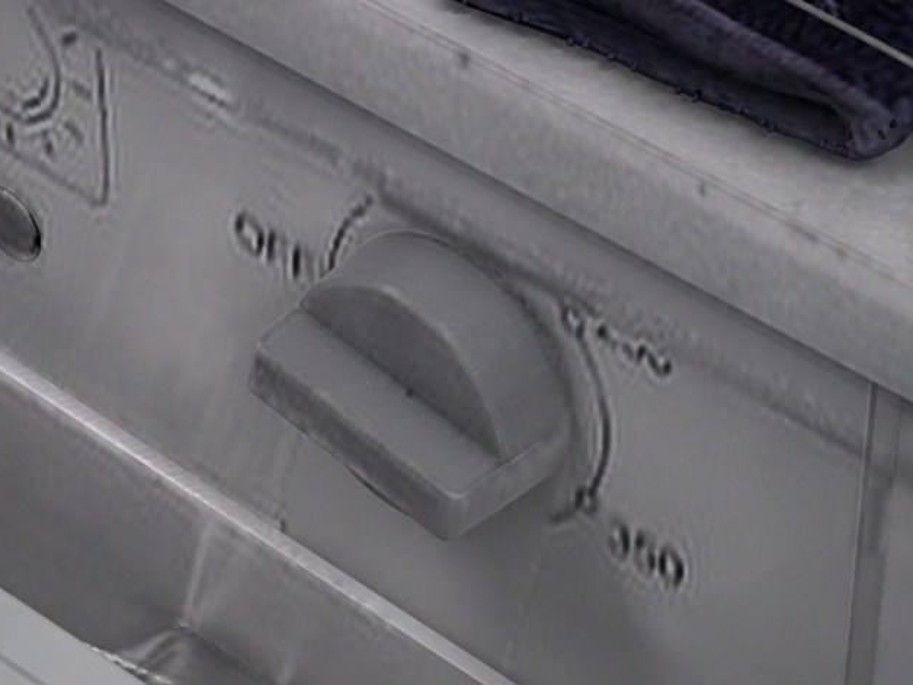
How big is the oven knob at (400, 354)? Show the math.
Real span ≈ 4.1 cm
Edges: (315, 284), (547, 476)
Span in pixels = √((547 - 315)² + (476 - 284)²) = 301 px
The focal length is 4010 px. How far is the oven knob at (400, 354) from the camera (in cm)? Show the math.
Distance from the camera = focal length · real span / span in pixels = 4010 · 4.1 / 301 = 54.6 cm
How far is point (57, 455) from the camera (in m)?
0.642
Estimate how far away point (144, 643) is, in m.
0.640
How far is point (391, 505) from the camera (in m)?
0.564
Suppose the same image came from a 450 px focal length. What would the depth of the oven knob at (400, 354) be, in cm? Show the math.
Distance from the camera = focal length · real span / span in pixels = 450 · 4.1 / 301 = 6.1 cm
